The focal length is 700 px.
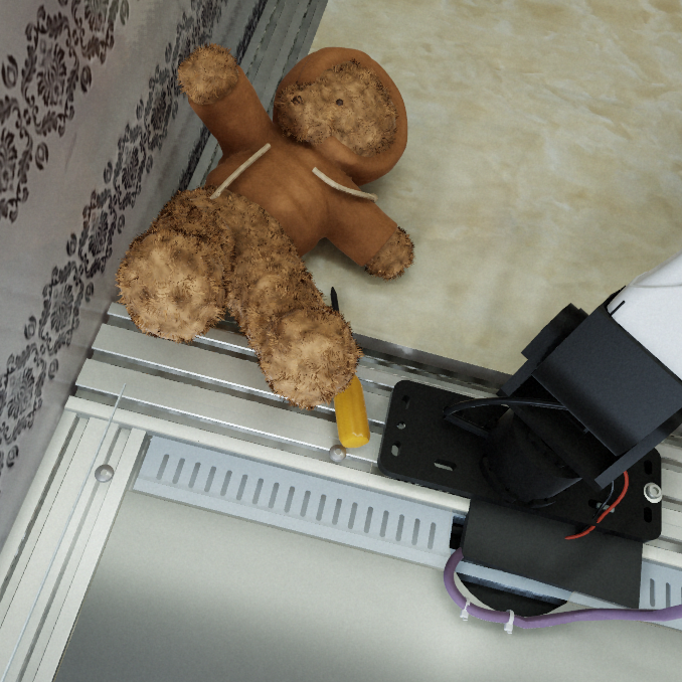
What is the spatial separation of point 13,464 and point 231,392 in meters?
0.15

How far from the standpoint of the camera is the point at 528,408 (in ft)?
1.40

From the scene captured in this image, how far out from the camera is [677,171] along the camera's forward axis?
65.8cm

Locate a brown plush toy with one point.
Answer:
(229, 256)

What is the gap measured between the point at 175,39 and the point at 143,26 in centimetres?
7.1

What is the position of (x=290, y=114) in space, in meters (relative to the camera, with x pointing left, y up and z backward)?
(0.037, 0.163, -0.506)

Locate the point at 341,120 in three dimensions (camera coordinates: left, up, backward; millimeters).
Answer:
(0, 162, -515)

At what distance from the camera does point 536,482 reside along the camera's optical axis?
1.448ft

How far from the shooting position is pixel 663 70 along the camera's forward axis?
72.2 cm

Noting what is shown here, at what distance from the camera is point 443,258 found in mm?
577

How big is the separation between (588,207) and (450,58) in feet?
0.67

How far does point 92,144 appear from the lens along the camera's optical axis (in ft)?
1.38

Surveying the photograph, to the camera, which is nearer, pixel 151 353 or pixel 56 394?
pixel 56 394

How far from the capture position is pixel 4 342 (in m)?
0.37

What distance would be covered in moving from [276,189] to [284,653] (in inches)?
12.09

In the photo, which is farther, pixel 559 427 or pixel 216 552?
pixel 216 552

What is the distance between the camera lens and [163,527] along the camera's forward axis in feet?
1.49

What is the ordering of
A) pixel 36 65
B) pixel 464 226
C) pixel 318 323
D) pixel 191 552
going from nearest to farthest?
pixel 36 65 < pixel 318 323 < pixel 191 552 < pixel 464 226
